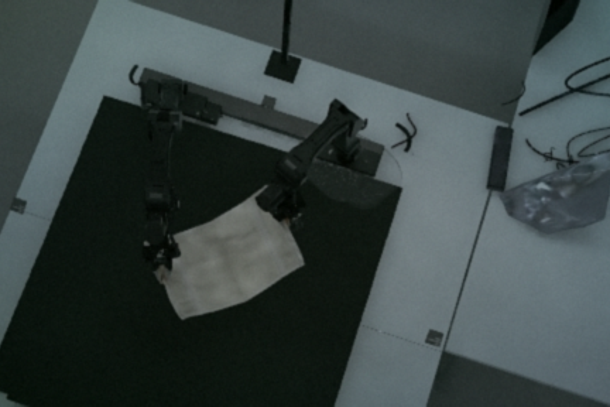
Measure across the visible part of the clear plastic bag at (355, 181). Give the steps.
Actual size ≈ 27.0 cm
Opposite edges: (316, 187), (402, 175)
Size in the image = √((402 - 316)² + (187 - 175)²) = 87 px
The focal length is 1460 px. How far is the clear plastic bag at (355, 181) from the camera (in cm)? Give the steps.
Depth = focal length · actual size / size in the image = 1460 · 27.0 / 87 = 453.1 cm
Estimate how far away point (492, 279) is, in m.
4.470
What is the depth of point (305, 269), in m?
4.439
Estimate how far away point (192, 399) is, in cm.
429.2
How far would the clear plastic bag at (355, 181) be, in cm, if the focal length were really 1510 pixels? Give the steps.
Depth = focal length · actual size / size in the image = 1510 · 27.0 / 87 = 468.6 cm
